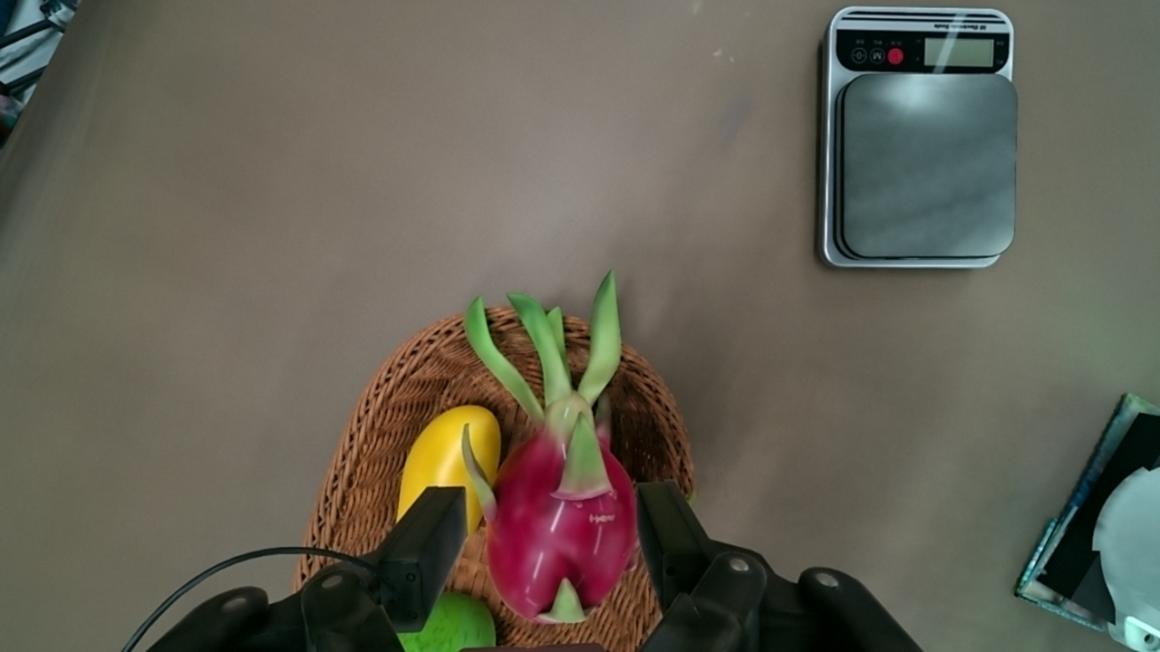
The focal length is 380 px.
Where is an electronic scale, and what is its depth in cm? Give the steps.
Pixel: (890, 151)
Edge pixels: (916, 267), (921, 8)
Span in pixels = sqrt((921 - 916)^2 + (267 - 8)^2) = 259 px
True span ≈ 20.2 cm
Distance from the camera = focal length * true span / span in pixels = 380 * 20.2 / 259 = 29.6 cm
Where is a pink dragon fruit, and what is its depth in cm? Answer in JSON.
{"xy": [571, 515], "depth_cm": 21.3}
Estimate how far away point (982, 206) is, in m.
0.294
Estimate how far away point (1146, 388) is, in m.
0.334
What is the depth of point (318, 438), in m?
0.326
